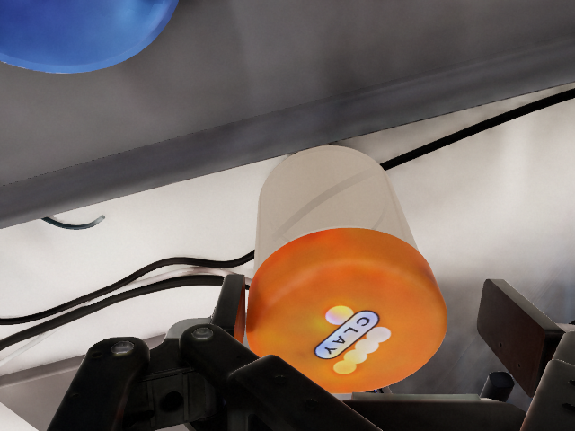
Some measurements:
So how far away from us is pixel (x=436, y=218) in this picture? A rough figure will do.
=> 23 centimeters.
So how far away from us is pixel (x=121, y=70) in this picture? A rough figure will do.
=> 18 centimeters.
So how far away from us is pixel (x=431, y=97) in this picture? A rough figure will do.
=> 18 centimeters.
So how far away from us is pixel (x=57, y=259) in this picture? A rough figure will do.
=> 24 centimeters.
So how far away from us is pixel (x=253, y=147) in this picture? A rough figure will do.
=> 19 centimeters.
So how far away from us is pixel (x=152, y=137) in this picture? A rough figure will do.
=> 20 centimeters.
